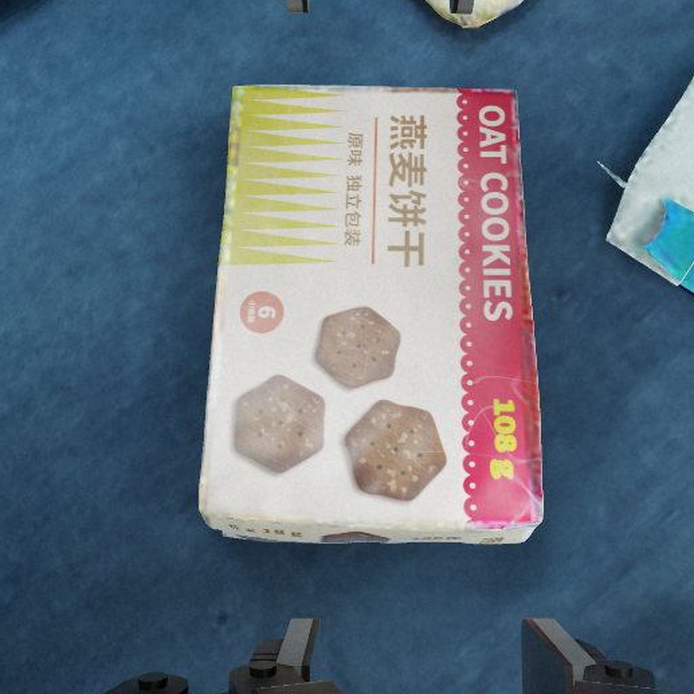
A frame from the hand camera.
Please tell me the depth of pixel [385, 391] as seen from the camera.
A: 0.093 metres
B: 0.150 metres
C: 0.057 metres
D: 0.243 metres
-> D
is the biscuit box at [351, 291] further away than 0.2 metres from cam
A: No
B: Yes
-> B
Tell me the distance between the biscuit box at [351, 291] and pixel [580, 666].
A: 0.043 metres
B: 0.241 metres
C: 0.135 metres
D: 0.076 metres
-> C
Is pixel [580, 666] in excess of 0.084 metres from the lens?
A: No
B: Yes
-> B
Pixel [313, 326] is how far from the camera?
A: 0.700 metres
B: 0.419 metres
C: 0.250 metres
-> C
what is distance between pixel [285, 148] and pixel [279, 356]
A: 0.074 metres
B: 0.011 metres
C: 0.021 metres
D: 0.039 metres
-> A
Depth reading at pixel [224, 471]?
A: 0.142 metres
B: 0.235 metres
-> B
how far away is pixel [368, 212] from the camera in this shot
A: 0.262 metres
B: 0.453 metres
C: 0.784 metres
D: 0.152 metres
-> A
